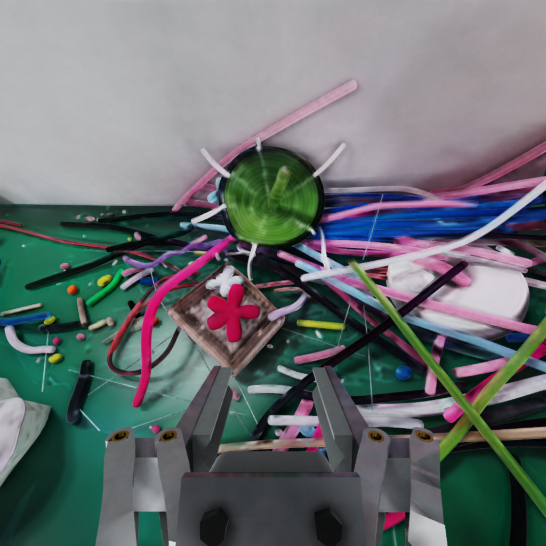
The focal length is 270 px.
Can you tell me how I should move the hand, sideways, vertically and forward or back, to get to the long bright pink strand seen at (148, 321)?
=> 110 millimetres left; 20 millimetres up; 62 millimetres forward.
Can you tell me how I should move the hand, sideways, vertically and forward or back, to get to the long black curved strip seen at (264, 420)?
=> 7 millimetres left; 62 millimetres down; 46 millimetres forward.
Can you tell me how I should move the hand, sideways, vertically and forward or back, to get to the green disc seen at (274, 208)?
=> 2 millimetres right; 130 millimetres up; 155 millimetres forward.
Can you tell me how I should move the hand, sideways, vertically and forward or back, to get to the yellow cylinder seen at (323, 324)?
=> 52 millimetres right; 5 millimetres up; 98 millimetres forward.
